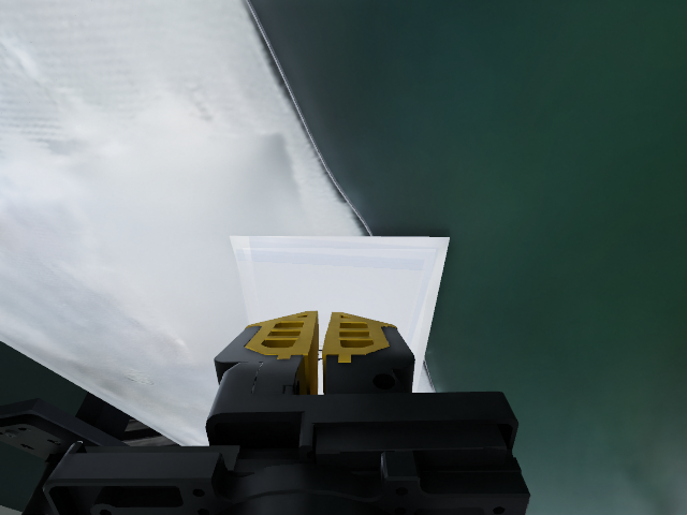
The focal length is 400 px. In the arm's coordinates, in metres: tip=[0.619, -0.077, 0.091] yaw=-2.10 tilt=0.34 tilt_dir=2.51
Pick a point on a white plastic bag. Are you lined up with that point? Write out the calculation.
White plastic bag: at (316, 260)
Where the gripper would land: (333, 234)
Gap right in the image ≈ -0.010 m
Gap up in the image ≈ -0.011 m
Image right, in the arm's axes = (cos(yaw), sin(yaw)) = (cos(-2.10), sin(-2.10)) = (-0.505, -0.863)
Image up, in the arm's axes = (-sin(yaw), cos(yaw)) = (0.863, -0.505)
Move = gap right · image right + gap up · image up = -0.010 · (-0.505, -0.863) + (-0.011) · (0.863, -0.505) = (-0.004, 0.014) m
Goal = tip + move = (0.619, -0.077) + (-0.004, 0.014) = (0.615, -0.063) m
Distance to move = √((-0.004)² + 0.014²) = 0.015 m
Lined up (within 0.02 m)? 0.015 < 0.02, so yes
